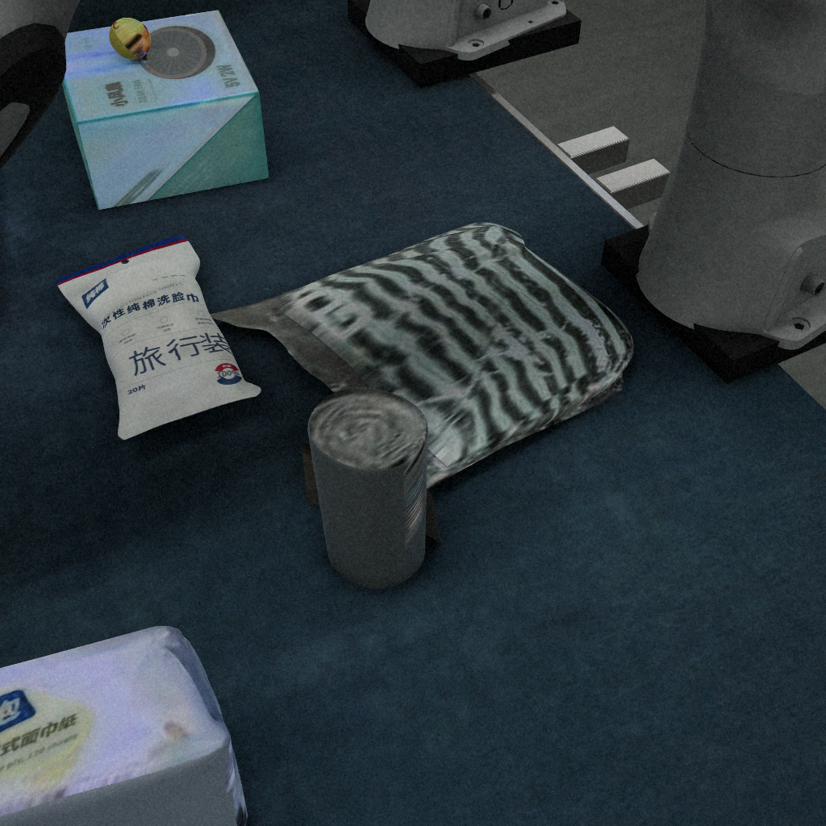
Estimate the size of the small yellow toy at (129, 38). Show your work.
Actual size ≈ 3.6 cm
Edge pixels: (129, 17), (129, 59)
Apparent size = 59 − 17 = 42 px
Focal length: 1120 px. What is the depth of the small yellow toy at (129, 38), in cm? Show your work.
Distance from the camera = focal length × actual size / apparent size = 1120 × 3.6 / 42 = 96.0 cm
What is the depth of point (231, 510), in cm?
78.7
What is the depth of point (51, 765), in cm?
54.5
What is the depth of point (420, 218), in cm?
102.4
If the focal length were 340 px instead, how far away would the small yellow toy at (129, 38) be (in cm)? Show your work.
Distance from the camera = focal length × actual size / apparent size = 340 × 3.6 / 42 = 29.1 cm
